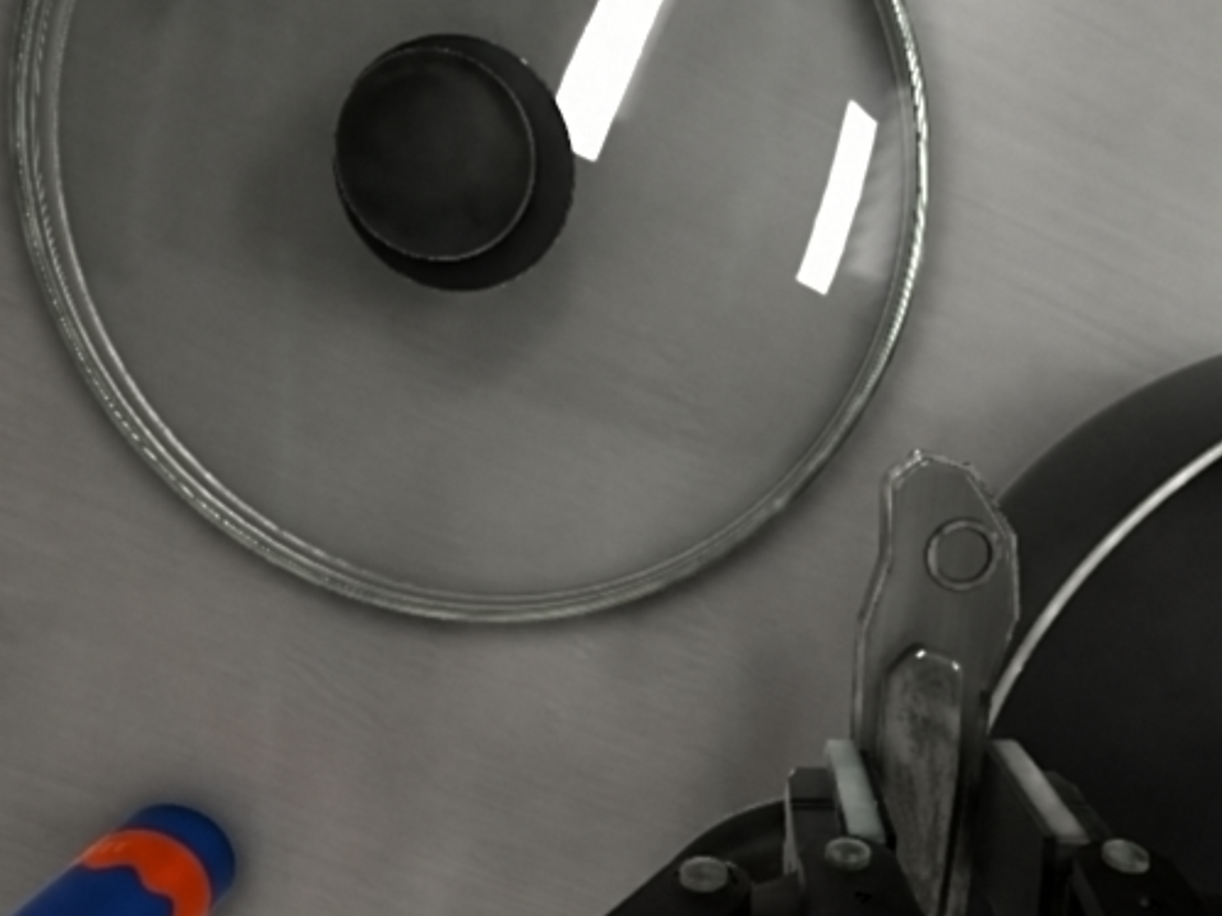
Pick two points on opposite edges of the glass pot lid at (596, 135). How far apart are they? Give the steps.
Actual size: about 24.3 cm
Edges: (9, 135), (929, 135)
Apparent size = 929 - 9 = 920 px
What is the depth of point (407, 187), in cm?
21.8
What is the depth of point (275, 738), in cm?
30.9
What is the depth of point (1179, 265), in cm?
28.2
